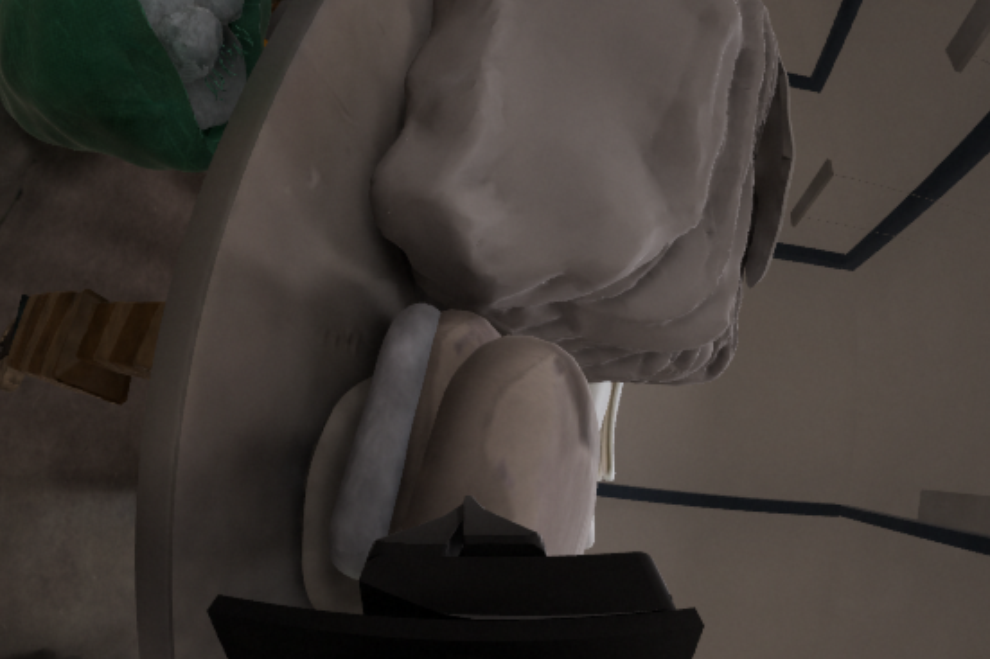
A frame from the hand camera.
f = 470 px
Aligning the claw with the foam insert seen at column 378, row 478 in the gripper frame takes 59 millimeters to the left and 28 millimeters down.
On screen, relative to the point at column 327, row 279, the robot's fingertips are lower.
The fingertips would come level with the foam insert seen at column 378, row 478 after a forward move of 85 millimeters.
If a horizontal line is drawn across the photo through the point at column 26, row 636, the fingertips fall above it.
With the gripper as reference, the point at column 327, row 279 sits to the left.
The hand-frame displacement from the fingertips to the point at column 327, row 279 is 100 millimeters to the left, 88 millimeters up and 140 millimeters forward.
